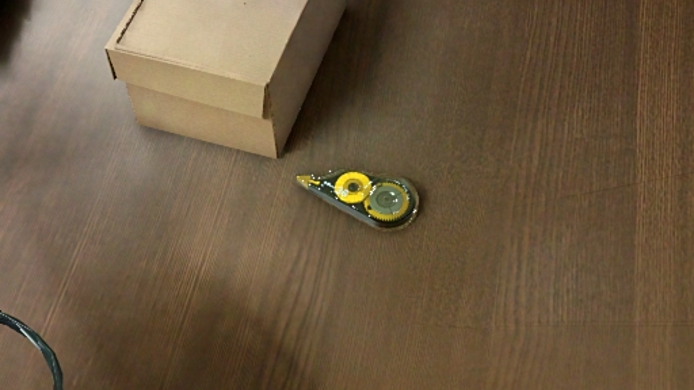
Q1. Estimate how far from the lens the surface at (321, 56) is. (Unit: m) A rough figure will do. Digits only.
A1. 0.90

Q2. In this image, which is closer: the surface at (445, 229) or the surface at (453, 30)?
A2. surface at (445, 229)

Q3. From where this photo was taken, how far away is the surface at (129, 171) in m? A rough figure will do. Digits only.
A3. 0.84

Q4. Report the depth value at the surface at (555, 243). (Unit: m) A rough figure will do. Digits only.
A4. 0.79

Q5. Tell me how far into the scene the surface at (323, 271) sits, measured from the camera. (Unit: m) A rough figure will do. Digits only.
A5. 0.78

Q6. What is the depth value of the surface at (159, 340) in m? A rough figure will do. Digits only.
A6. 0.75

